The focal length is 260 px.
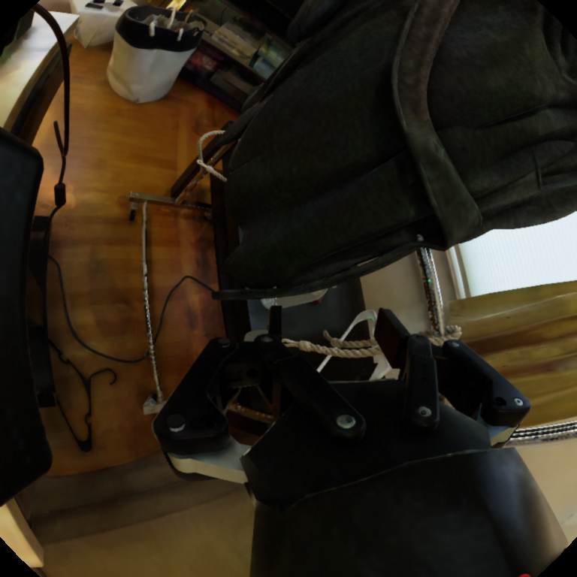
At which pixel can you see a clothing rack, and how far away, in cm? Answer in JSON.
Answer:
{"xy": [153, 408], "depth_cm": 66.4}

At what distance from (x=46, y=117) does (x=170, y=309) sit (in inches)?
39.50

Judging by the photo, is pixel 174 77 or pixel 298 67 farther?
pixel 174 77

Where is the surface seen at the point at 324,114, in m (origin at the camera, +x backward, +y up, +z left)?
(-0.317, 0.249, -0.052)

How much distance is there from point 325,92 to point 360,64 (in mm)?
68

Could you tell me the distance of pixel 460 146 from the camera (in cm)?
22.8

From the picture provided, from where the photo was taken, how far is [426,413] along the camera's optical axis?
67 mm

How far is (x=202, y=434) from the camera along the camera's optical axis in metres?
0.06

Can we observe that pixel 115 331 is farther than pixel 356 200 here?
Yes

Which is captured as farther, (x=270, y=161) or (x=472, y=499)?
(x=270, y=161)

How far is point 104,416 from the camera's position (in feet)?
2.08

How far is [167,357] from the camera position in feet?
2.79

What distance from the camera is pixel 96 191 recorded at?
2.452ft

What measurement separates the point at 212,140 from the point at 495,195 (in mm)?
807

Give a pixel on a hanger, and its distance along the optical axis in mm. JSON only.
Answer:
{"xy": [88, 442], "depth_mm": 560}

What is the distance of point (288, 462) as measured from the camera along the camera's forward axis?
59mm

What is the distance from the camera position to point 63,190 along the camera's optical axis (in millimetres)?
407

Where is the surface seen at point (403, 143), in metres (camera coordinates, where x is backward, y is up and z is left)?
(-0.266, 0.177, -0.140)

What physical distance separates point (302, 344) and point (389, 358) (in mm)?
270

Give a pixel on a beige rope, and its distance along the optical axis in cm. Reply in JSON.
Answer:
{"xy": [363, 353], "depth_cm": 33.8}
